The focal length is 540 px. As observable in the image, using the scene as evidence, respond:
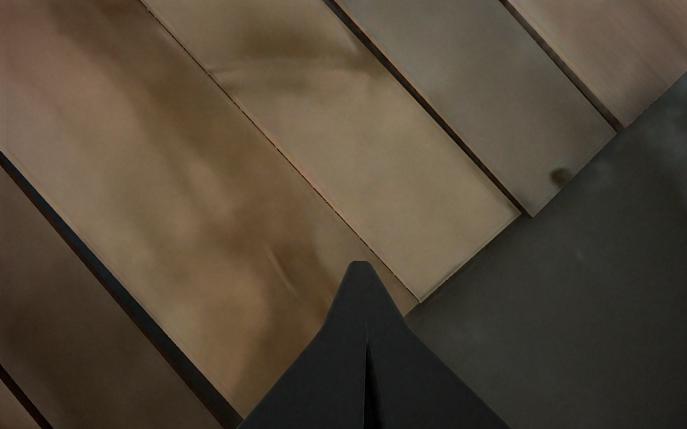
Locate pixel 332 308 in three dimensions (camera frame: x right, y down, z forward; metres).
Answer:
(-0.002, 0.017, 0.098)

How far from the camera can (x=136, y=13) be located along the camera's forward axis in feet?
0.714

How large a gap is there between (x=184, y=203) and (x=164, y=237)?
0.015m

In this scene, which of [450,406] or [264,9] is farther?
[264,9]

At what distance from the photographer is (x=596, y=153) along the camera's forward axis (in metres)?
0.216

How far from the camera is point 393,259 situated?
8.37 inches

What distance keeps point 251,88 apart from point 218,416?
130 millimetres

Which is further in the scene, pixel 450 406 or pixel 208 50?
pixel 208 50

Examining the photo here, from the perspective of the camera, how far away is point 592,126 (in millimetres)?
216

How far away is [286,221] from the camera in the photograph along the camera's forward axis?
0.213 metres

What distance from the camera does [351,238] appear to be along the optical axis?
0.213 metres

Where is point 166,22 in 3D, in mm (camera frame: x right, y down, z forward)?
(-71, -77, 217)

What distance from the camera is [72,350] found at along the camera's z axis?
0.688 ft

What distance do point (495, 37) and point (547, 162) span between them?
54mm

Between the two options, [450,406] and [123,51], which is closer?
[450,406]

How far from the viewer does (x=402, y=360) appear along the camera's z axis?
0.081 metres

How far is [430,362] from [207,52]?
0.574 ft

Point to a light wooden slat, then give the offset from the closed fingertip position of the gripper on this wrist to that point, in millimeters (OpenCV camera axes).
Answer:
[392,207], offset (15, -18, 86)
